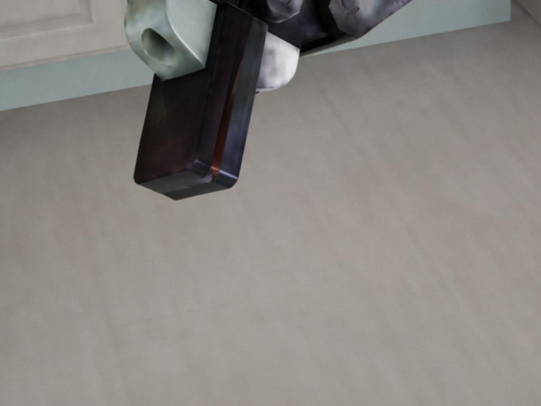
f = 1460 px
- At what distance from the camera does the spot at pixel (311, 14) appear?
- 12.7in
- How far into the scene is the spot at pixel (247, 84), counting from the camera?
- 11.9in
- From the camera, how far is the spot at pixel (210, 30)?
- 12.0in
